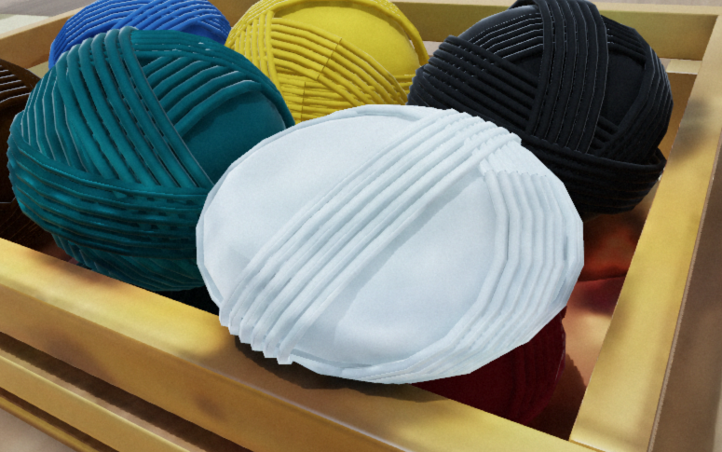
Prompt: Now find how far the white yarn ball located at <401, 242> is from the surface at <297, 131>. (Unit: centimeters)
Response: 5.5 centimeters

Prompt: how much further is the surface at <297, 131> than the white yarn ball located at <401, 242> from the cam
(Unit: centimeters)
Response: 4.1 centimeters

Prompt: Distance between the surface at <150, 61> and the surface at <609, 241> please
(Unit: centimeters)
Response: 20.6 centimeters

Prompt: How much farther away does the surface at <113, 140> sit than the surface at <483, 286> (centimeters)?
Response: 5.8 centimeters

